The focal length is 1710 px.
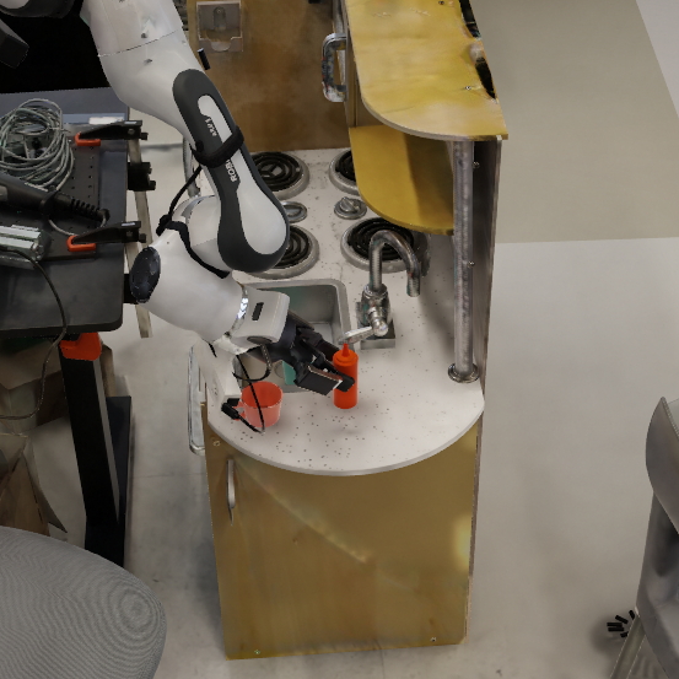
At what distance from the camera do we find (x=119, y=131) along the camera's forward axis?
2.597 m

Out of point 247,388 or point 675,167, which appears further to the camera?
point 675,167

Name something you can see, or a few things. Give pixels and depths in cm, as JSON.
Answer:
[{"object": "coiled gray cable", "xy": [20, 109], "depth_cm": 255.4}]

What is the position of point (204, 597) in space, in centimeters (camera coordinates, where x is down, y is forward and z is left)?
(43.0, 284.3, 22.5)

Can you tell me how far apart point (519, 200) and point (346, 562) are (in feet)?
4.348

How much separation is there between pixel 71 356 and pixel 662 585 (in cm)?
91.4

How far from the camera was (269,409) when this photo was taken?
2.310 meters

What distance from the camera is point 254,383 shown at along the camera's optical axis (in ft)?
7.704

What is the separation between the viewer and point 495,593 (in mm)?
2842

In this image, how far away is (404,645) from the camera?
9.020 ft

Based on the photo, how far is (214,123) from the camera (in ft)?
6.830

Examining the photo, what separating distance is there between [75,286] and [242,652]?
71.4 centimetres

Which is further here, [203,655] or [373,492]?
[203,655]

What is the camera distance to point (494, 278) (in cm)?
349.9

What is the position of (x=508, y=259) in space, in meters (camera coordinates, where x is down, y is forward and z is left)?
(-0.166, 3.546, -0.352)

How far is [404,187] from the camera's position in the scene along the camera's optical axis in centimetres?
234.7

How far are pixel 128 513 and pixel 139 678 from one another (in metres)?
0.879

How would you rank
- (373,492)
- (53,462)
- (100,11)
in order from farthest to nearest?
(53,462) → (373,492) → (100,11)
